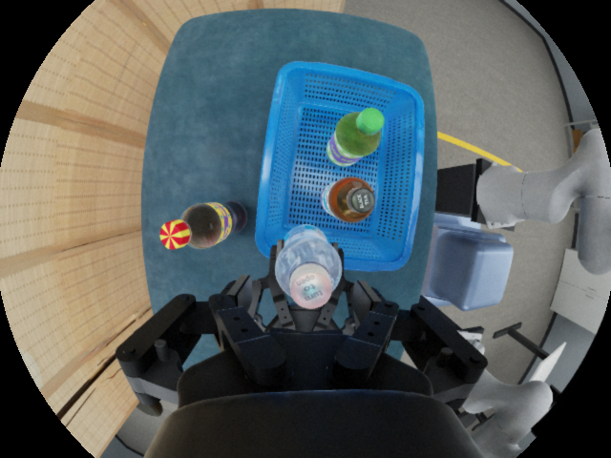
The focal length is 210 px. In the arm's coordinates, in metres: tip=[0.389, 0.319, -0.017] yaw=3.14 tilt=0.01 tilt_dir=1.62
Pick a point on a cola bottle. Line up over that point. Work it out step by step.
Cola bottle: at (211, 228)
Where the gripper would land: (302, 284)
Gap right in the image ≈ -0.115 m
Gap up in the image ≈ 0.024 m
Image right, in the arm's axes = (cos(yaw), sin(yaw)) = (cos(3.14), sin(3.14)) = (-1.000, 0.002)
Image up, in the arm's axes = (-sin(yaw), cos(yaw)) = (-0.002, -1.000)
Move = gap right · image right + gap up · image up = -0.115 · (-1.000, 0.002) + 0.024 · (-0.002, -1.000) = (0.115, -0.024) m
Target = tip + move = (0.389, 0.319) + (0.115, -0.024) = (0.504, 0.295) m
Distance to move = √(0.115² + (-0.024)²) = 0.117 m
Lined up to begin with (within 0.02 m)? 0.117 ≥ 0.02, so no
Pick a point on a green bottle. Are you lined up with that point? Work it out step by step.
Green bottle: at (355, 143)
Where the gripper would land: (302, 284)
Gap right in the image ≈ 0.062 m
Gap up in the image ≈ 0.143 m
Image right, in the arm's axes = (cos(yaw), sin(yaw)) = (cos(3.14), sin(3.14)) = (-1.000, 0.002)
Image up, in the arm's axes = (-sin(yaw), cos(yaw)) = (-0.002, -1.000)
Move = gap right · image right + gap up · image up = 0.062 · (-1.000, 0.002) + 0.143 · (-0.002, -1.000) = (-0.062, -0.143) m
Target = tip + move = (0.389, 0.319) + (-0.062, -0.143) = (0.327, 0.176) m
Distance to move = √((-0.062)² + (-0.143)²) = 0.156 m
Lined up (within 0.02 m)? 0.156 ≥ 0.02, so no
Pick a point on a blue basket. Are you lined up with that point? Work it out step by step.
Blue basket: at (406, 104)
Where the gripper would land: (302, 284)
Gap right in the image ≈ 0.187 m
Gap up in the image ≈ 0.267 m
Image right, in the arm's axes = (cos(yaw), sin(yaw)) = (cos(3.14), sin(3.14)) = (-1.000, 0.002)
Image up, in the arm's axes = (-sin(yaw), cos(yaw)) = (-0.002, -1.000)
Move = gap right · image right + gap up · image up = 0.187 · (-1.000, 0.002) + 0.267 · (-0.002, -1.000) = (-0.188, -0.267) m
Target = tip + move = (0.389, 0.319) + (-0.188, -0.267) = (0.201, 0.052) m
Distance to move = √((-0.188)² + (-0.267)²) = 0.327 m
Lined up (within 0.02 m)? 0.327 ≥ 0.02, so no
